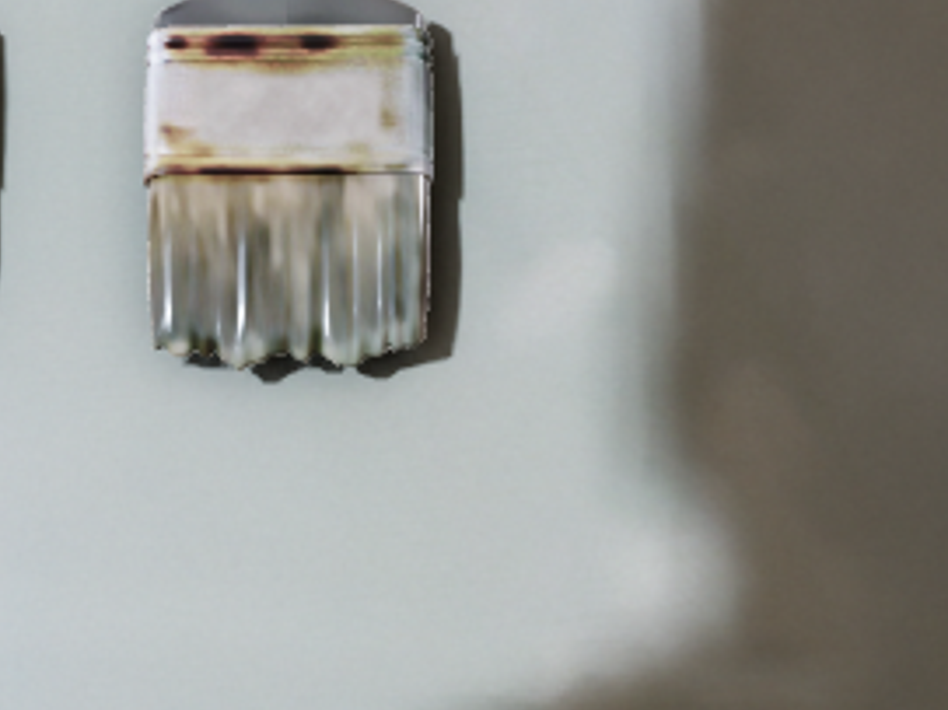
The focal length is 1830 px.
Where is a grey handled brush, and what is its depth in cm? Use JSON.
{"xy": [260, 99], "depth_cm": 39.1}
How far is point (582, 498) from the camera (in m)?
0.38
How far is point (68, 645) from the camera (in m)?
0.37
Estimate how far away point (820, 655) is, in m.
0.37
